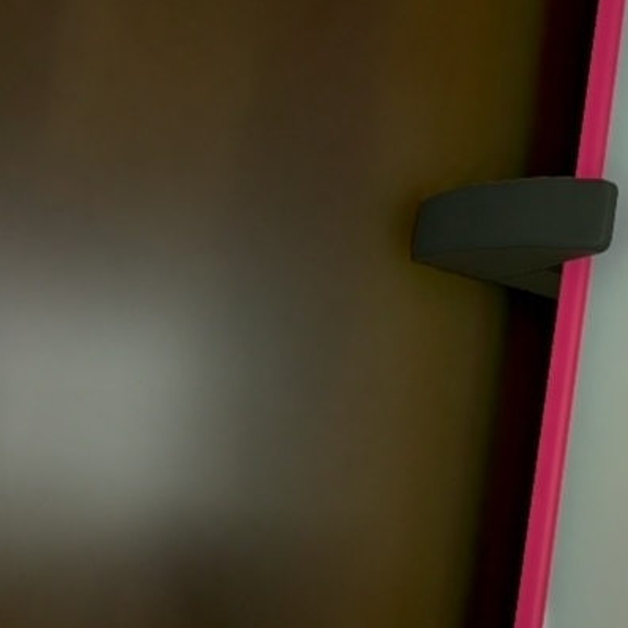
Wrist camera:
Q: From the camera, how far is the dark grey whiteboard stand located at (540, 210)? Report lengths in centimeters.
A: Approximately 18.5 centimetres.
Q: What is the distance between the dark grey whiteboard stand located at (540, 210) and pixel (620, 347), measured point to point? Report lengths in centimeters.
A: Approximately 2.9 centimetres.
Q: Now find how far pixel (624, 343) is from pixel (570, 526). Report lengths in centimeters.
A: Approximately 3.4 centimetres.
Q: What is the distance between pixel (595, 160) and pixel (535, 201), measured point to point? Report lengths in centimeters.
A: Approximately 1.9 centimetres.
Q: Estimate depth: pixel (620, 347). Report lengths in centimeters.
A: Approximately 19.0 centimetres.
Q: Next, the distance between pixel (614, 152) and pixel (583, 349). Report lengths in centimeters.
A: Approximately 3.8 centimetres.
